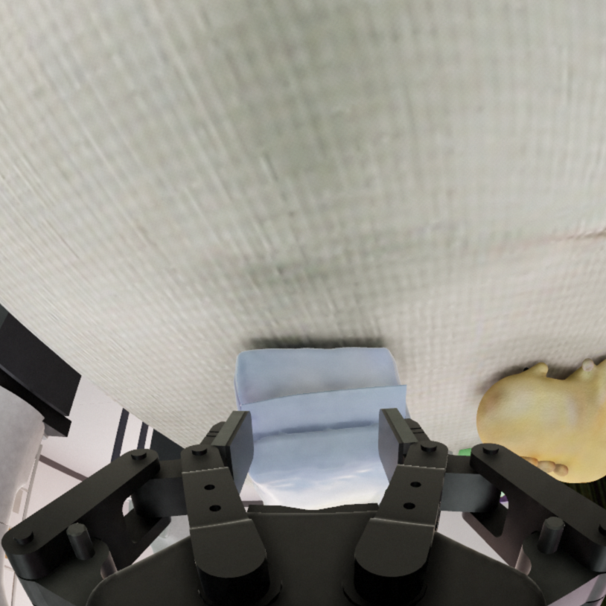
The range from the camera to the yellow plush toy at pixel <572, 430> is 23.4 centimetres.
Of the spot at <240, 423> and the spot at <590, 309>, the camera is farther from the spot at <590, 309>.
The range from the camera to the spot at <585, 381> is 26.6 centimetres.
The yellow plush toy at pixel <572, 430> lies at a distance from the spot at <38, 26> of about 41.6 centimetres.
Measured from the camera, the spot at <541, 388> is 25.0 centimetres away.
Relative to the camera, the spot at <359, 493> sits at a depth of 21.8 centimetres.
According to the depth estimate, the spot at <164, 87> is 12.8 centimetres from the camera.
